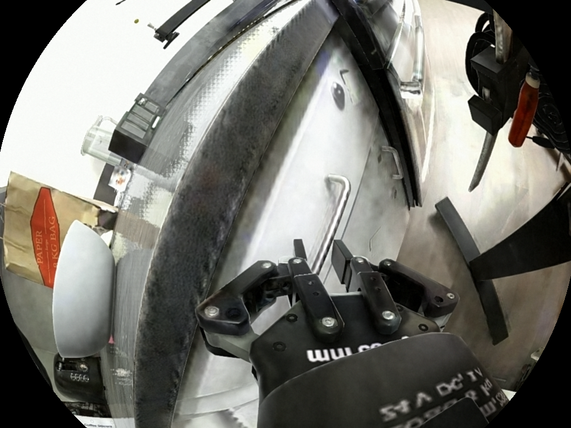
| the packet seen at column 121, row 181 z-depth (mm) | 375 |
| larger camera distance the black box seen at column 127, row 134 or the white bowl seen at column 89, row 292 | black box |
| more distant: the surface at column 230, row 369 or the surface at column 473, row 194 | surface at column 473, row 194 |
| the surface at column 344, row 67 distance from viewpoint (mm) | 184 |
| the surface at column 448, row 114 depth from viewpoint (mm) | 733 |
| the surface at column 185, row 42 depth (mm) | 503 |
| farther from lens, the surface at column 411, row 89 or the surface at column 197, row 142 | surface at column 411, row 89 |
